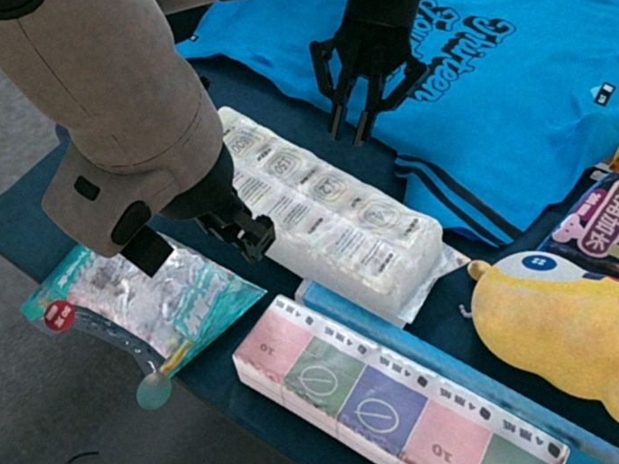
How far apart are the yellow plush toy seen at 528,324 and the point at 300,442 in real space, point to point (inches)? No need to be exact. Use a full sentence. Measured point to point, the yellow plush toy seen at 528,324 and the point at 300,442 are 9 in apart.
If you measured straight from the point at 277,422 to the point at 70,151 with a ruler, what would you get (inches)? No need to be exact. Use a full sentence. Measured in 3D, the distance from the point at 277,422 to the point at 70,151 is 12 in.
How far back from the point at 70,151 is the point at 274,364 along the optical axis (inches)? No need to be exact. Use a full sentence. With the point at 70,151 set to zero depth, the point at 274,364 sits at 5 in.
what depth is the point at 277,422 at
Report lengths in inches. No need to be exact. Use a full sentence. Seen from the camera, the point at 277,422 lies at a depth of 21 in.
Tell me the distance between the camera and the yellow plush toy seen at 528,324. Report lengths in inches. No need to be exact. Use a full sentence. The estimated depth of the yellow plush toy seen at 528,324 from the camera is 19 in.
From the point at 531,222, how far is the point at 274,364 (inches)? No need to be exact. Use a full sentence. The point at 531,222 and the point at 274,364 sit about 13 in from each other.
